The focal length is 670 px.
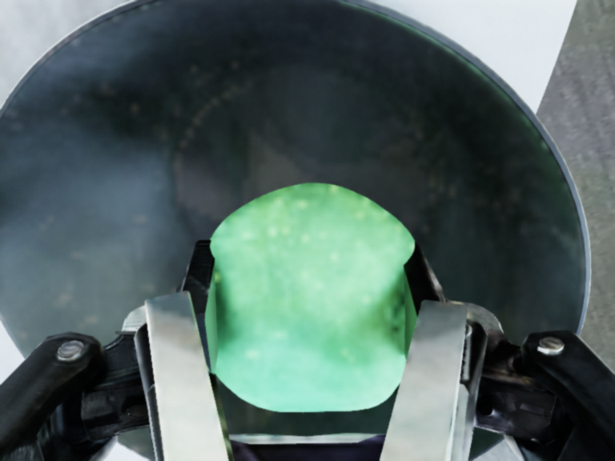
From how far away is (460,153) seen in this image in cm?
21.7

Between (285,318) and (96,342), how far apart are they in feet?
0.143

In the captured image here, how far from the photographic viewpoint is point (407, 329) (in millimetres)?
168

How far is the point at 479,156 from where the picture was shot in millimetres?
210

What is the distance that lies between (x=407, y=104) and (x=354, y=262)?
0.243 ft

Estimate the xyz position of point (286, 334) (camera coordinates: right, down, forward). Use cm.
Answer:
(-0.5, 2.5, 16.2)

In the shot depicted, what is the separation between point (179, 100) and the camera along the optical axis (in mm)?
224

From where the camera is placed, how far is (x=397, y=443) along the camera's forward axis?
4.16 inches

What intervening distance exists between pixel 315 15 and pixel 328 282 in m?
0.078

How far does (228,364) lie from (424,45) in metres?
0.099

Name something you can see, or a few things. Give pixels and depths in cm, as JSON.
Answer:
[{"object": "green toy food", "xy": [303, 266], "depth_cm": 16.1}]

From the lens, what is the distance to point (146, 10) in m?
0.159

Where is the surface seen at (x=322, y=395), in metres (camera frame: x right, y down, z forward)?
(0.004, 0.042, 0.171)

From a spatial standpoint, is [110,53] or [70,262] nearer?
[110,53]

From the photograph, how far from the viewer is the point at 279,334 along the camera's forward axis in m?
0.163

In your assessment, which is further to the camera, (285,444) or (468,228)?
(468,228)

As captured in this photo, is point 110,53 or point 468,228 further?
point 468,228

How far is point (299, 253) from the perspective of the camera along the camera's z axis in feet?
0.532
